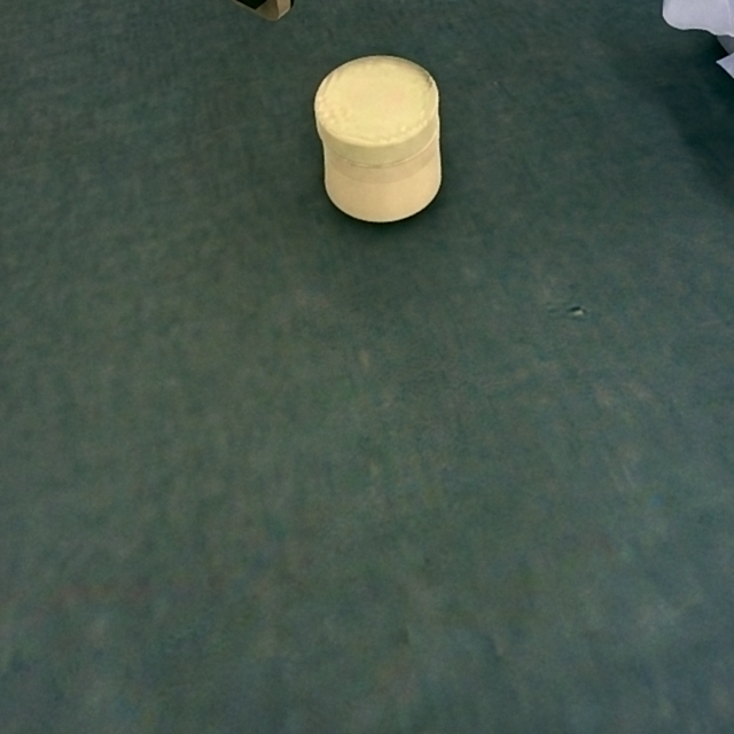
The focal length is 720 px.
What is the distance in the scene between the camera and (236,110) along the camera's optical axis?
369 millimetres

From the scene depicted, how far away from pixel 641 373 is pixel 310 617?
157 millimetres

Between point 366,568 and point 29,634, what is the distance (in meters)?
0.120

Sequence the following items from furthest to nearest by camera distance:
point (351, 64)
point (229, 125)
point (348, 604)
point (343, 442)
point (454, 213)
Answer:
point (229, 125) > point (454, 213) > point (351, 64) > point (343, 442) > point (348, 604)

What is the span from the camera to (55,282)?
324 mm

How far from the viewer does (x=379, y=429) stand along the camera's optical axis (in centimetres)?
28.0

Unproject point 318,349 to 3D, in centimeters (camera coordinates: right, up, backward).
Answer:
(-2.0, 0.7, -29.9)

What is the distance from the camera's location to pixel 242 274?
0.320 m

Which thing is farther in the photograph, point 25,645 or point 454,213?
point 454,213

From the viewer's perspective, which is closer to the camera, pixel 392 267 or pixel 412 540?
pixel 412 540

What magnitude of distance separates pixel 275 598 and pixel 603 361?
15.5 cm

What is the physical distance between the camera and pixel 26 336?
31.1cm

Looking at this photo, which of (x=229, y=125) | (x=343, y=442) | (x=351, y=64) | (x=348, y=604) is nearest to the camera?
(x=348, y=604)

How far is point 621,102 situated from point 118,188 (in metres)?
0.248

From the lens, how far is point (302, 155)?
351 mm

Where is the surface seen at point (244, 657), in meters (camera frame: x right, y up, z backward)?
(-0.041, -0.098, -0.244)

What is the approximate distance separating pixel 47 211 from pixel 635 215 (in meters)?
0.273

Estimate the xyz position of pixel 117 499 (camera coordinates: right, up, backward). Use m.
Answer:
(-0.094, -0.050, -0.274)

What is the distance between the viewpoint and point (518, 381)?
0.286m

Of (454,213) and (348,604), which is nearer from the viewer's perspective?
(348,604)

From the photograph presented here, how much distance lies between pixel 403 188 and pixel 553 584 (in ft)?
0.553

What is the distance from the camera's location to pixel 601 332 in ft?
0.966

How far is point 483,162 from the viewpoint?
0.342 m
